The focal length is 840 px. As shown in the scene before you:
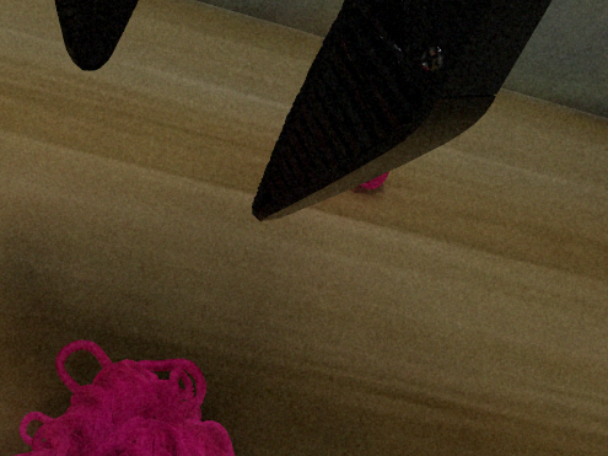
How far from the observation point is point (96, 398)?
21.0cm

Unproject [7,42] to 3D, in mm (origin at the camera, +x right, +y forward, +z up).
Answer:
(-139, 390, 87)

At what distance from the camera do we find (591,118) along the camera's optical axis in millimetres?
569

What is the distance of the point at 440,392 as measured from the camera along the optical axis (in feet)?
0.982

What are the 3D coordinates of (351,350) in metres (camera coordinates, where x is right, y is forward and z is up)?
(0.017, 0.300, -0.044)

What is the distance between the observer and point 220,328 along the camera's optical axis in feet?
0.934

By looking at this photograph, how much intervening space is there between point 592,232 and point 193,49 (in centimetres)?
22.5

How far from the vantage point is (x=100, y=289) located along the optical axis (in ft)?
0.914

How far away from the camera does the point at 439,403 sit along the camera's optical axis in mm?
294

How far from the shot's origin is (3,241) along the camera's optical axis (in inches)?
11.04

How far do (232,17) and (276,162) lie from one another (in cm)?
34.0

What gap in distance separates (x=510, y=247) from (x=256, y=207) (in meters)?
0.233

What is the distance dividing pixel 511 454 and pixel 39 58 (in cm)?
26.7

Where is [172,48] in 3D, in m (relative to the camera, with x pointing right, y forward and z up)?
(-0.069, 0.444, 0.094)

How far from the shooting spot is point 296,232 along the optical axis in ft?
1.140

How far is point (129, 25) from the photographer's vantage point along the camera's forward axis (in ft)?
1.471
